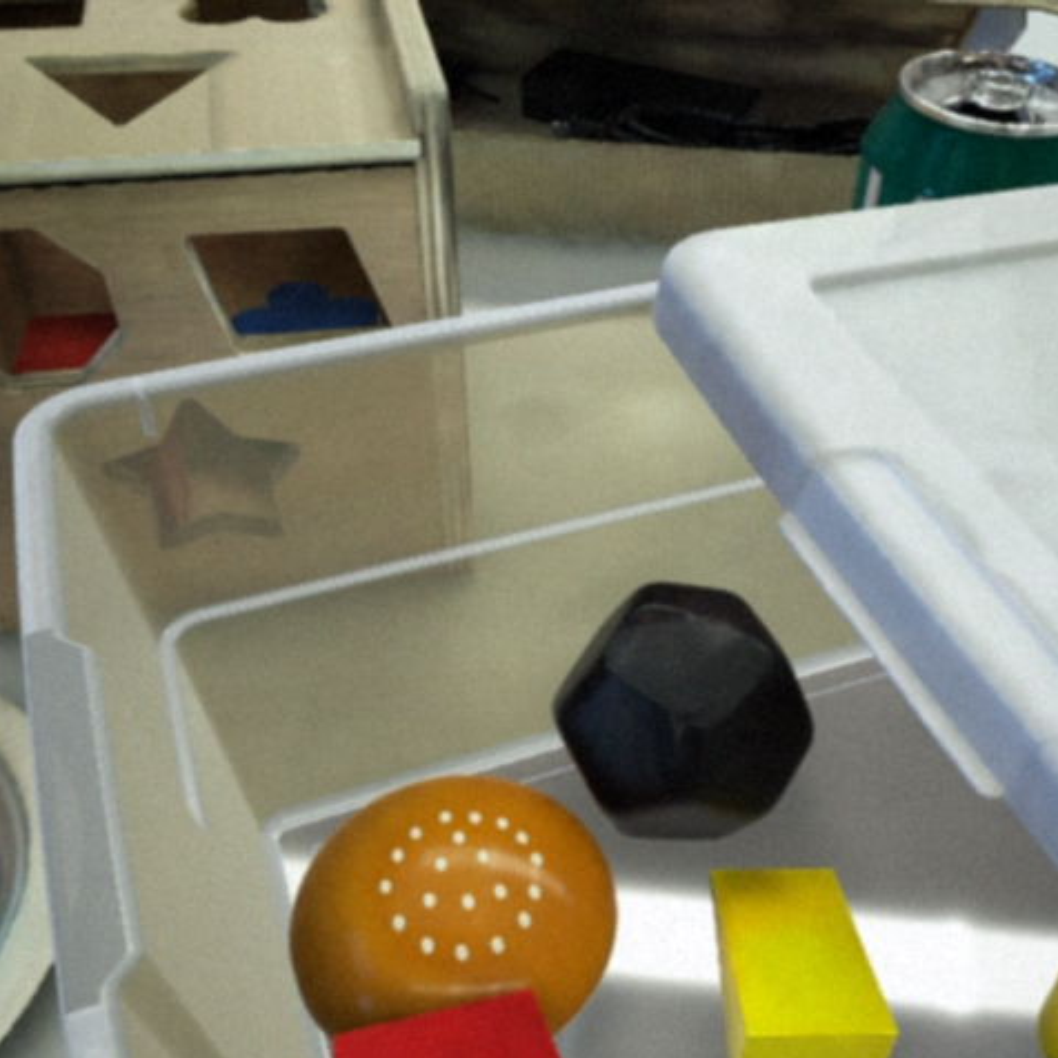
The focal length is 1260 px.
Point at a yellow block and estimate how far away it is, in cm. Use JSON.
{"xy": [790, 1010], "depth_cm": 24.5}
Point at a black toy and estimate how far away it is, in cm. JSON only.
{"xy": [727, 703], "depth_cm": 27.7}
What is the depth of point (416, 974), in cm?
25.4
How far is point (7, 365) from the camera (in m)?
0.385
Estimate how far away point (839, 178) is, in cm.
49.7
